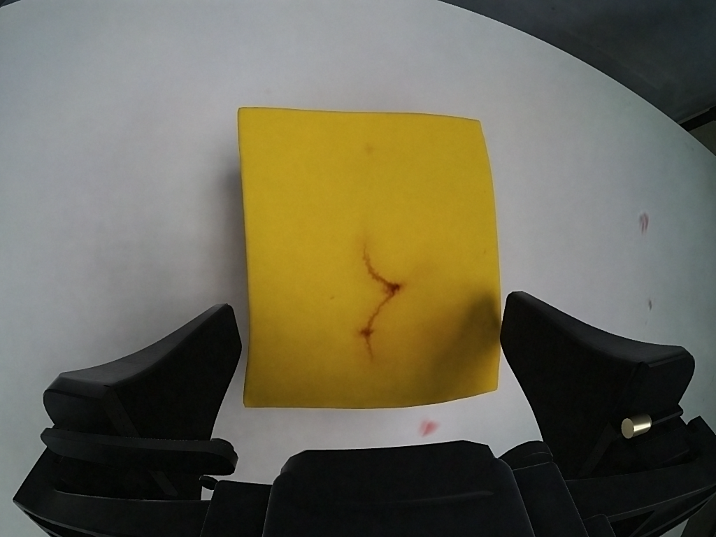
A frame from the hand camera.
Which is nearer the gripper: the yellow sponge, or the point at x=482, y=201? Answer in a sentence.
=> When the yellow sponge and the point at x=482, y=201 are compared by distance to the fingertips, the closer is the yellow sponge.
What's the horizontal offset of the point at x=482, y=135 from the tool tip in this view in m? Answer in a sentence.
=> The arm's lateral step to align the jaws with the point at x=482, y=135 is 0.049 metres right.
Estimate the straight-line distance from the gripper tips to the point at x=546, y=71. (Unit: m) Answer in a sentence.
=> The separation between the fingertips and the point at x=546, y=71 measures 0.246 metres.
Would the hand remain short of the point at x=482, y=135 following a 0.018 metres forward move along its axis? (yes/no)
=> Yes.
